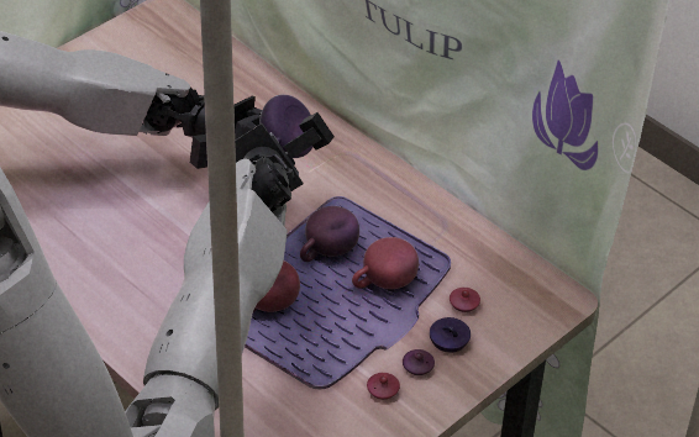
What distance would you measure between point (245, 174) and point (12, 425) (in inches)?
49.46

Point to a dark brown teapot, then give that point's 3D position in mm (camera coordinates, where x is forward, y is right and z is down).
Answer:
(329, 221), at (2458, -30, 4)

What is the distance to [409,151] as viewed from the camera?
262.6 cm

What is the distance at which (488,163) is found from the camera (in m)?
2.503

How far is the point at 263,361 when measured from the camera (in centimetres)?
234.4

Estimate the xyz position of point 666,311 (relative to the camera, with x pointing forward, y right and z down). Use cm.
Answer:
(342.6, 65.7, 19.4)

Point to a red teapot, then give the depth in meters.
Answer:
[382, 259], 2.405 meters

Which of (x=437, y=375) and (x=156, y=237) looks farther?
(x=156, y=237)

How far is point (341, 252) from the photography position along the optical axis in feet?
8.055

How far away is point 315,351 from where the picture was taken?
2356 mm

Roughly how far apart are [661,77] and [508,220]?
48.68 inches

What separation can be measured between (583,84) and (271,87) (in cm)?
66.9

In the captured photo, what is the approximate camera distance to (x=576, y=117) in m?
2.306

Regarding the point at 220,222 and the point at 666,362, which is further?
the point at 666,362

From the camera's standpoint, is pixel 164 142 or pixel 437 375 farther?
pixel 164 142

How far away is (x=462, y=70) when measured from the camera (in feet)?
7.998

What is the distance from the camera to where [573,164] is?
235.0 cm

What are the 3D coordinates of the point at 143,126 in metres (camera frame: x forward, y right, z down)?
(2.513, -0.308, -0.138)

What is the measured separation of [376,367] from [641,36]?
0.597m
